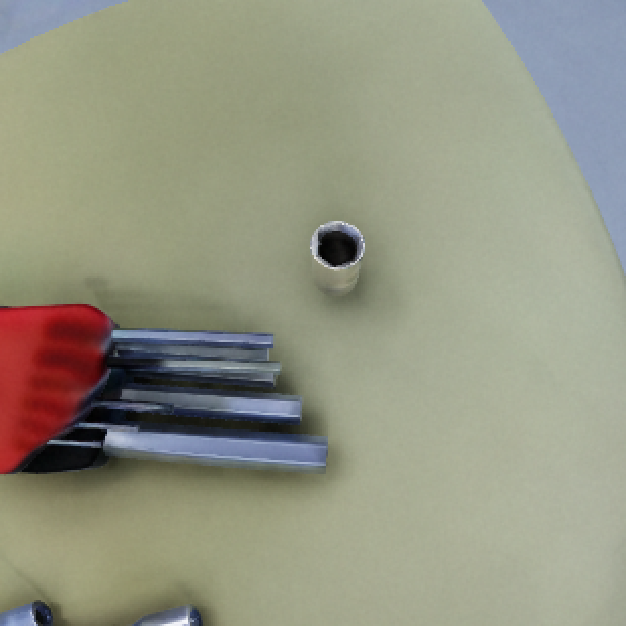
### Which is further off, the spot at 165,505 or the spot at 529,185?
The spot at 529,185

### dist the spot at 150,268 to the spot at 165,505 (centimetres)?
Approx. 7.8 centimetres

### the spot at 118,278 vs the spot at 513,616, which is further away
The spot at 118,278

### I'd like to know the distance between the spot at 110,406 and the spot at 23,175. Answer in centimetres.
Approx. 11.2 centimetres

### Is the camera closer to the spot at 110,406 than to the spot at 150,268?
Yes

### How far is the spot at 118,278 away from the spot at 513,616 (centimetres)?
Approx. 17.3 centimetres

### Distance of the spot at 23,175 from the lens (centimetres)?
Approx. 17.7 centimetres

